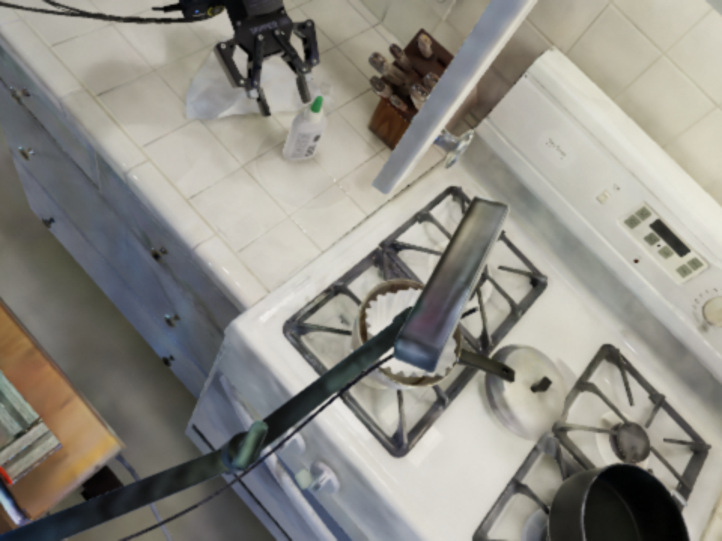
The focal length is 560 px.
The depth gap between the cupboard door at pixel column 426, row 122 and the farther metal pot lid at pixel column 543, row 380 is 54.8 cm.
Seen from the camera, of the counter drawer at pixel column 48, row 158 and the point at column 360, row 447 the further one is the counter drawer at pixel column 48, row 158.
The depth of the burner grate at pixel column 297, row 323 is 80.9 cm.
The distance between the camera and the white glue bottle at pixel column 298, row 140 comes out to 89.3 cm.
Weighing the point at column 71, row 281 against the point at column 531, row 45 for camera distance, the nearer is the point at column 531, row 45.
As far as I can tell, the point at column 710, row 316 is 87.8 cm from the camera.
